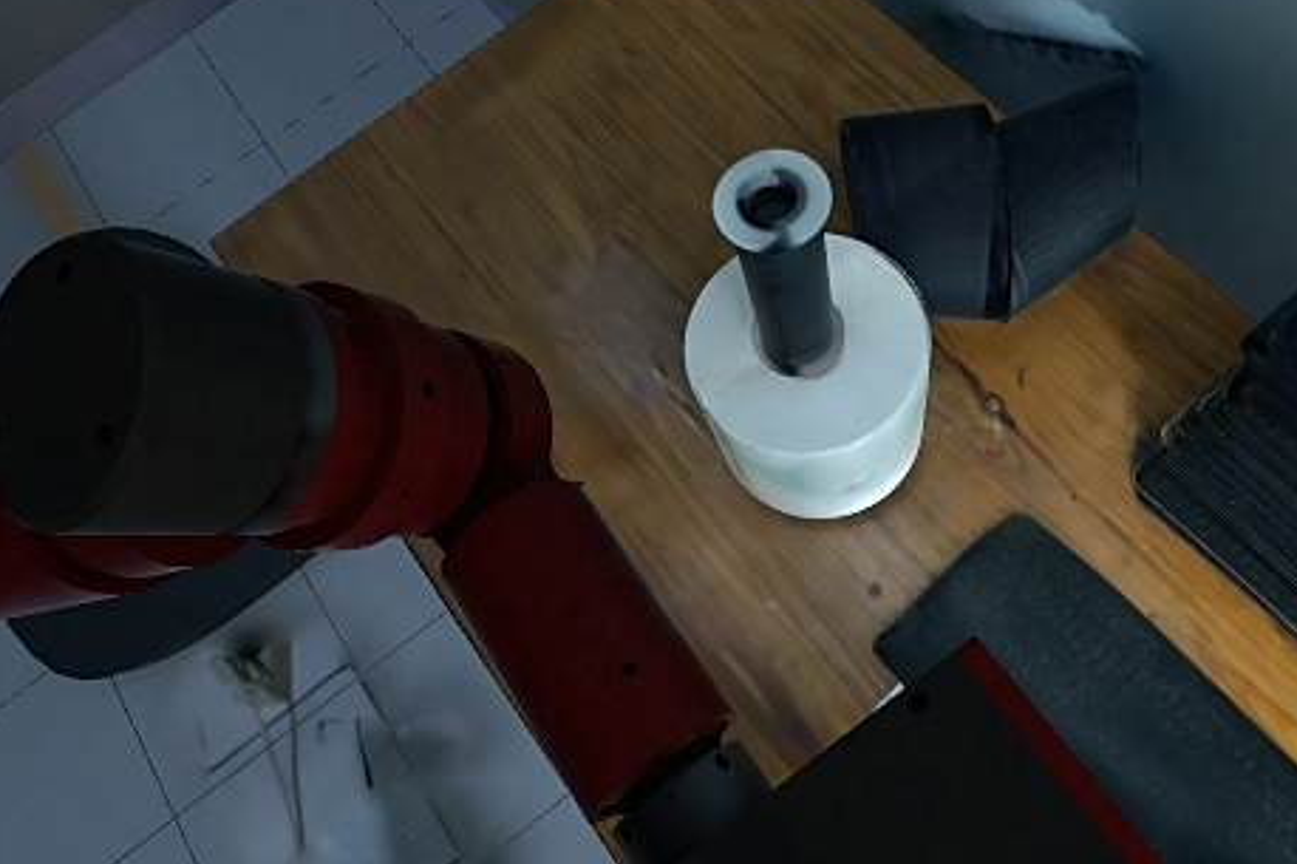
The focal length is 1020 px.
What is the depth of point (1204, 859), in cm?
43.3
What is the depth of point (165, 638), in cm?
136.4
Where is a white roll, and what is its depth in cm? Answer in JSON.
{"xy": [867, 392], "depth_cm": 42.4}
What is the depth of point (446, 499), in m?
0.25
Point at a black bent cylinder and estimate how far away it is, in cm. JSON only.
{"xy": [927, 216], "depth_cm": 46.1}
